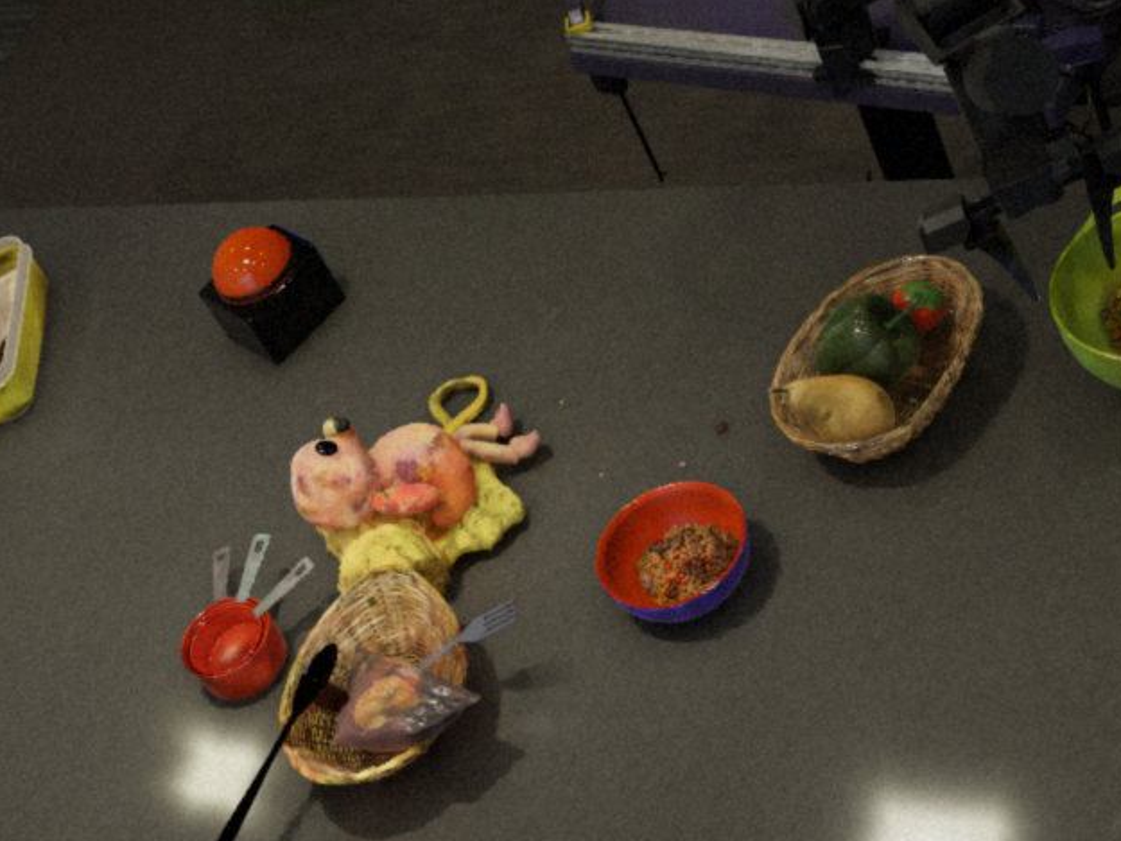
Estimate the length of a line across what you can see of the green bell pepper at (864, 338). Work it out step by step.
True size ≈ 8.7 cm
Opposite edges: (818, 337), (919, 341)
Size in the image = √((919 - 818)² + (341 - 337)²) = 101 px
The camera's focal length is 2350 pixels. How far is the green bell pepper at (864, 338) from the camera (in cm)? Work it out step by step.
Distance from the camera = focal length · true size / size in the image = 2350 · 8.7 / 101 = 202.4 cm
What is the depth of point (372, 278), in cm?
248.6
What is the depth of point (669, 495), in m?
2.068
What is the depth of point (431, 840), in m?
2.010
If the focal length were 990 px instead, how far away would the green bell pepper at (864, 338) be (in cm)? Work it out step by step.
Distance from the camera = focal length · true size / size in the image = 990 · 8.7 / 101 = 85.3 cm
